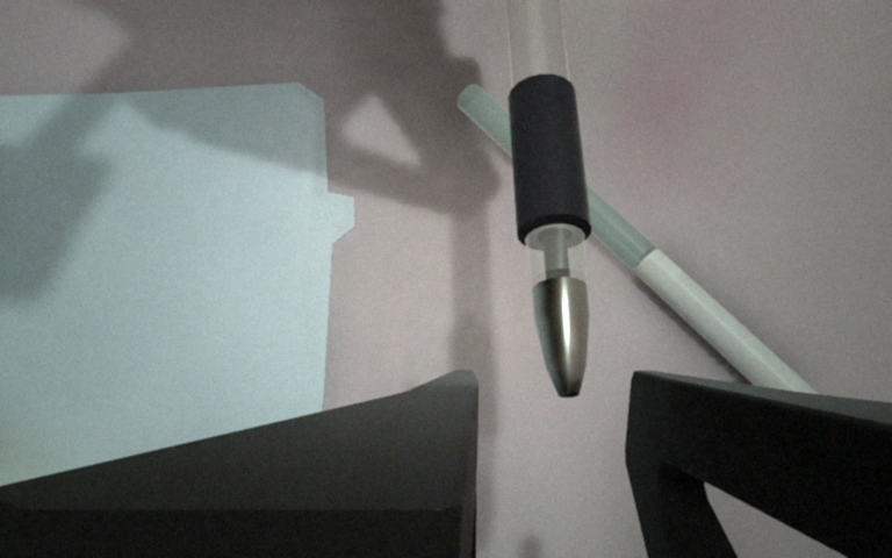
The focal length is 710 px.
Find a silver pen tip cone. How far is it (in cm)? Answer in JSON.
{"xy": [554, 302], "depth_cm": 9.7}
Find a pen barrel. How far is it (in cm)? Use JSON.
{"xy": [733, 336], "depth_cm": 17.0}
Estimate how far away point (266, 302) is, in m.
0.181
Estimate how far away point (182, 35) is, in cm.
22.7
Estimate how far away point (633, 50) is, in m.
0.223
